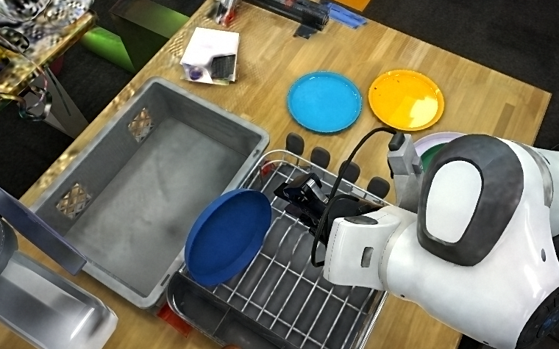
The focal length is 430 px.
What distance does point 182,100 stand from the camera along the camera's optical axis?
90.4 centimetres

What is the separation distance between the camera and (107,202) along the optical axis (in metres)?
0.903

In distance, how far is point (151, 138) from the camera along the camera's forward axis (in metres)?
0.973

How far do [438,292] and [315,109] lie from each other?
69.2cm

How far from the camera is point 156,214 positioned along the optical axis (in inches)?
35.08

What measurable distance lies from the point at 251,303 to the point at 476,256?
1.638ft

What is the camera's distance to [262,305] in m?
0.776

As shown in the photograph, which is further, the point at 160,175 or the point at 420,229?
the point at 160,175

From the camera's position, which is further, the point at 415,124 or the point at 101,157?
the point at 415,124

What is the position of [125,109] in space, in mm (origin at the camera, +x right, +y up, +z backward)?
(-313, 132, -866)

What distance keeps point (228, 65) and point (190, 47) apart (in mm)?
117

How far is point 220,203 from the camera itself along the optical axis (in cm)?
66.1

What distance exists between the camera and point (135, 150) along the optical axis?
0.952 metres

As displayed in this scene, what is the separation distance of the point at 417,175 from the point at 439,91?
61.8 cm

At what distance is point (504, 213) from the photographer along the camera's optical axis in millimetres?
335

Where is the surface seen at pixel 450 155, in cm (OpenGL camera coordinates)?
(14.7, 1.6, -36.6)

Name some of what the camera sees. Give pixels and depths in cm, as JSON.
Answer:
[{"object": "bright blue plate", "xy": [338, 98], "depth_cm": 102.4}, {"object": "yellow plate", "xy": [409, 95], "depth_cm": 102.8}, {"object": "white packet", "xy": [218, 57], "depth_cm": 105.8}, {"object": "dark blue plate", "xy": [208, 255], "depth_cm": 72.7}]

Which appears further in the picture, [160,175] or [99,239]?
[160,175]
